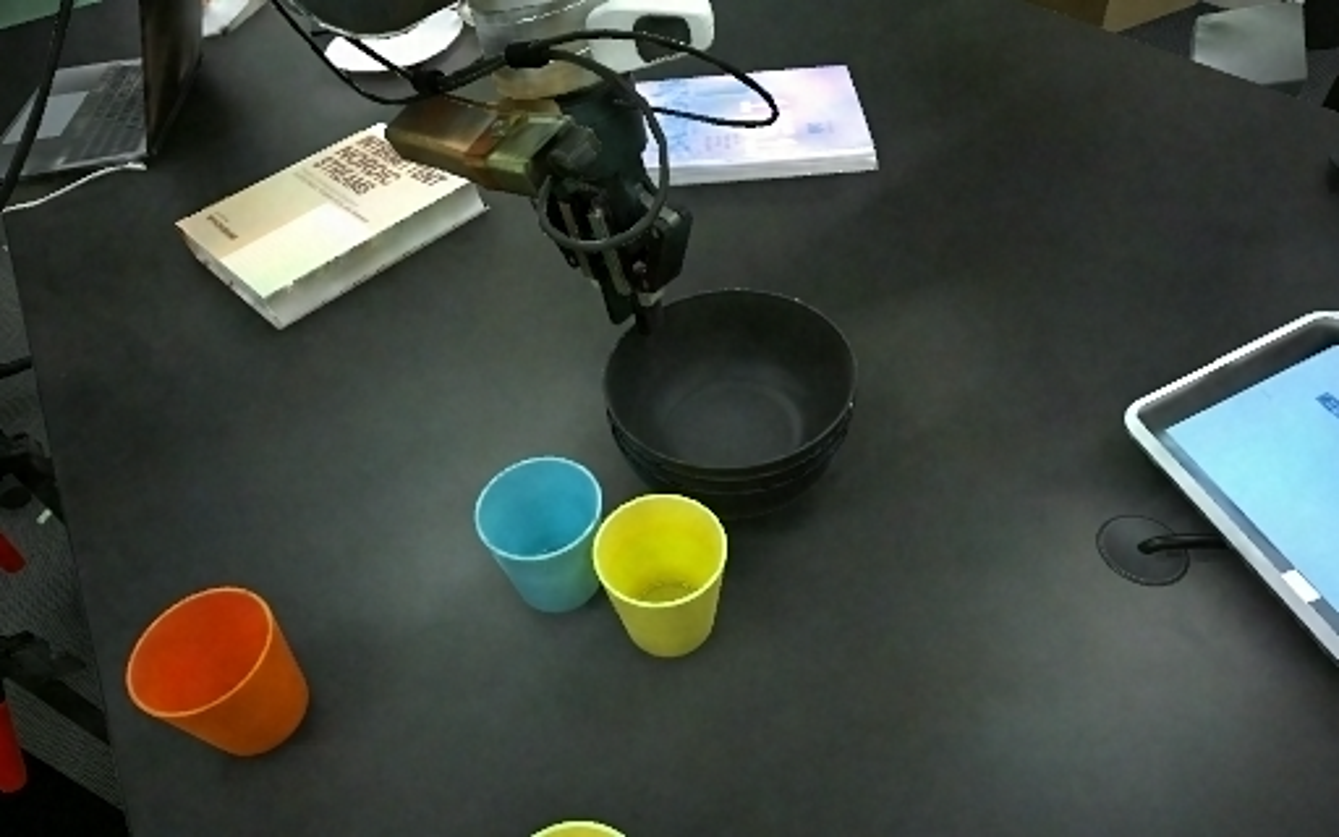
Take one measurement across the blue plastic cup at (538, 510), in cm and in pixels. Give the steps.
Actual size ≈ 9.6 cm
Edges: (538, 458), (538, 609)
Size in the image = 609 - 458 = 151 px
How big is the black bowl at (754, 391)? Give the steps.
Actual size ≈ 17.3 cm
Edges: (601, 383), (857, 383)
Size in the image = 857 - 601 = 256 px
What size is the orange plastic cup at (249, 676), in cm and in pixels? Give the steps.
Actual size ≈ 10.1 cm
Edges: (147, 627), (308, 705)
Size in the image = √((308 - 147)² + (705 - 627)²) = 179 px
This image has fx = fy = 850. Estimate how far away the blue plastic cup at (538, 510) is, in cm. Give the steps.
Distance from the camera = focal length · actual size / size in the image = 850 · 9.6 / 151 = 54.0 cm
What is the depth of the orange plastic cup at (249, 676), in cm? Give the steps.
Distance from the camera = focal length · actual size / size in the image = 850 · 10.1 / 179 = 48.0 cm
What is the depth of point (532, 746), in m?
0.499
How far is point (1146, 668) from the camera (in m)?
0.503
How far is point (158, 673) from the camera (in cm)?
47.8
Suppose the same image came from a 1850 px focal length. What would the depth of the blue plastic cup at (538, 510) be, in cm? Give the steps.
Distance from the camera = focal length · actual size / size in the image = 1850 · 9.6 / 151 = 117.6 cm
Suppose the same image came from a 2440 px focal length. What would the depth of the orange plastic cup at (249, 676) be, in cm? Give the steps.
Distance from the camera = focal length · actual size / size in the image = 2440 · 10.1 / 179 = 137.7 cm
